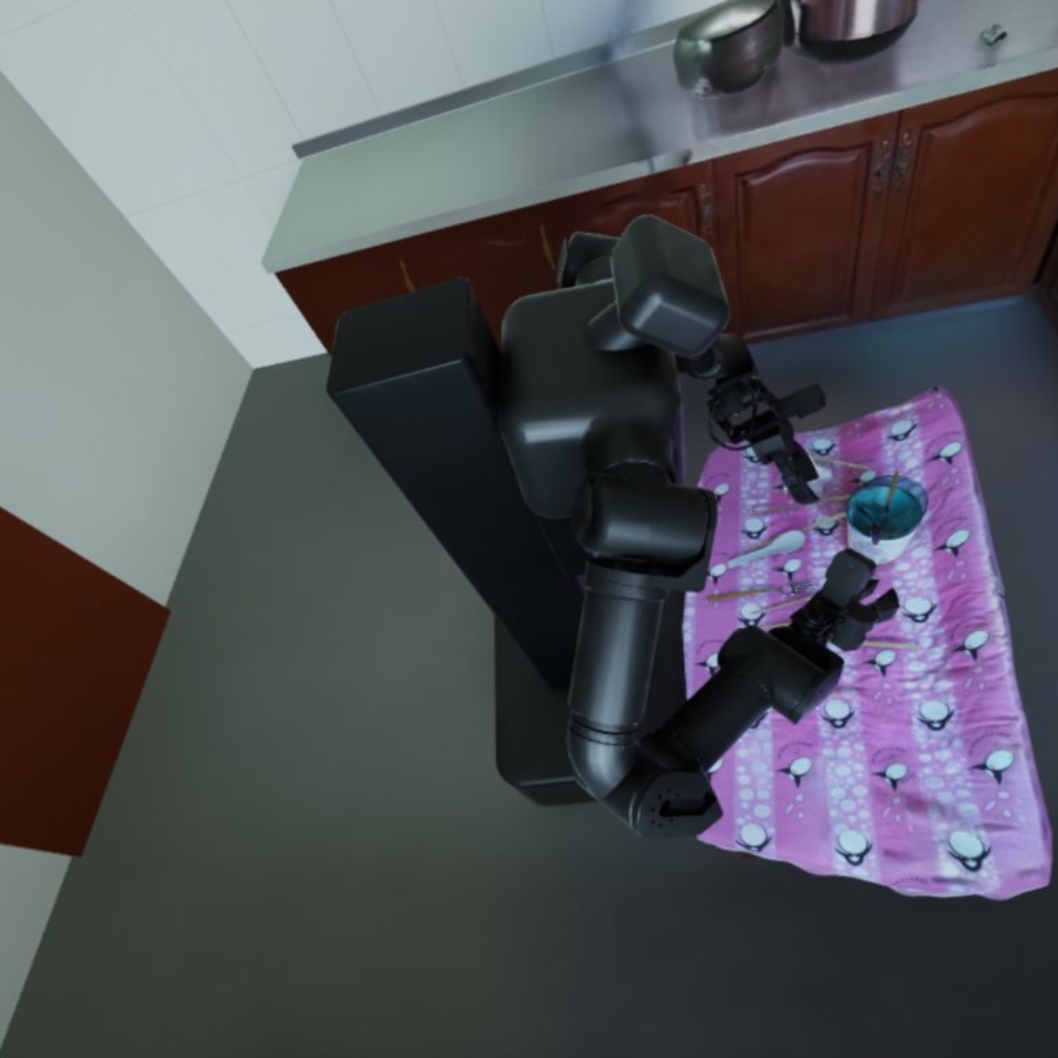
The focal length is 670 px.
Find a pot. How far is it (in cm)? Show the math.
Pixel: (752, 40)
Edges: (672, 49), (780, 49)
Size in pixels = 780 - 672 = 108 px
Physical size ~ 27.2 cm
Depth = focal length * physical size / size in pixels = 670 * 27.2 / 108 = 168.7 cm
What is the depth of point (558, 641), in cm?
135.9
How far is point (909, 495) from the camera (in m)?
1.224
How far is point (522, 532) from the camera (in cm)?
102.5
